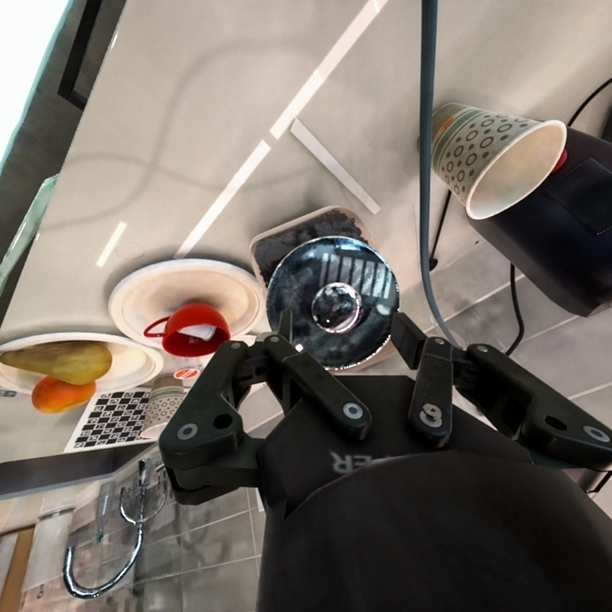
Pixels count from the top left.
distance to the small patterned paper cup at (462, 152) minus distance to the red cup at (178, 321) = -9.5 cm
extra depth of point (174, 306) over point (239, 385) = 25.3 cm
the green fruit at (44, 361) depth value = 32.3 cm
